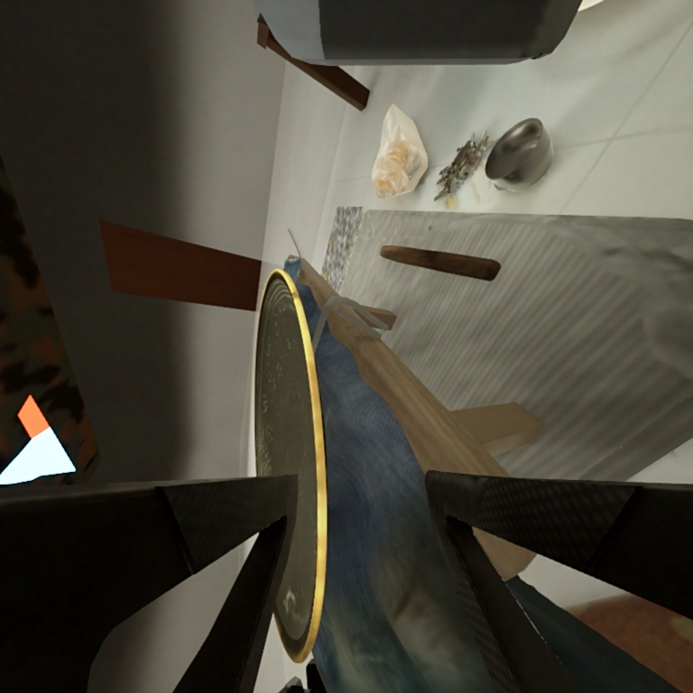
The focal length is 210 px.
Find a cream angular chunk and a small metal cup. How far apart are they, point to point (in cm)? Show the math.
Cream angular chunk: at (404, 169), depth ≈ 44.4 cm
Small metal cup: at (513, 173), depth ≈ 26.9 cm
Offset in the image plane ≈ 18.2 cm
Depth offset = 44.4 - 26.9 = 17.5 cm
Distance = √(offset in the image plane² + depth offset²) = √(18.2² + 17.5²) = 25.2 cm
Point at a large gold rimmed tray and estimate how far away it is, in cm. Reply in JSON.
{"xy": [285, 373], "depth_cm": 27.9}
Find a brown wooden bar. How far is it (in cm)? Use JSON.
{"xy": [438, 263], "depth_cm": 37.6}
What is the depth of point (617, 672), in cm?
7.4
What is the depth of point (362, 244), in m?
0.683
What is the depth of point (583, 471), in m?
0.230
